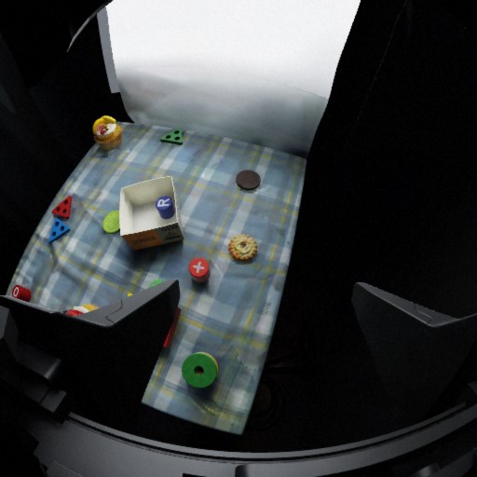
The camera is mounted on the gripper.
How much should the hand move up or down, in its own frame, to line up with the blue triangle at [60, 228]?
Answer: 30 mm down.
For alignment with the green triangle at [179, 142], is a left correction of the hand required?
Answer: Yes.
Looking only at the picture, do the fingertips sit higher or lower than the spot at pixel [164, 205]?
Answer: Lower.
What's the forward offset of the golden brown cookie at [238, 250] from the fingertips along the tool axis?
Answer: Approximately 232 mm.
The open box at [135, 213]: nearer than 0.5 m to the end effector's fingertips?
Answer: Yes.
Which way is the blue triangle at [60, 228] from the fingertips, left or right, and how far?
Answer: 366 mm to the left.
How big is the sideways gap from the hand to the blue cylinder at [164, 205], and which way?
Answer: 144 mm to the left.
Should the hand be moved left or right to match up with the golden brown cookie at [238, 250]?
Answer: Left.
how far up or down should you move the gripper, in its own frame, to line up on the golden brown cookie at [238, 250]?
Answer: 62 mm down.
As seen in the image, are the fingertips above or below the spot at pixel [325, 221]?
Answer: Below.
